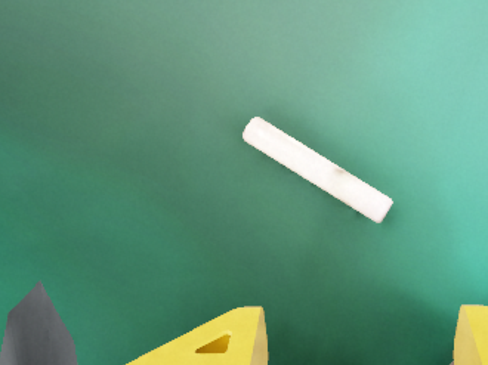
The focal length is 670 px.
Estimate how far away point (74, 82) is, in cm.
14.2
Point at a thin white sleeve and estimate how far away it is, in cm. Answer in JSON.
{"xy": [269, 139], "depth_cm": 13.4}
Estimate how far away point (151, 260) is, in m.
0.14
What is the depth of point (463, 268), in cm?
13.9
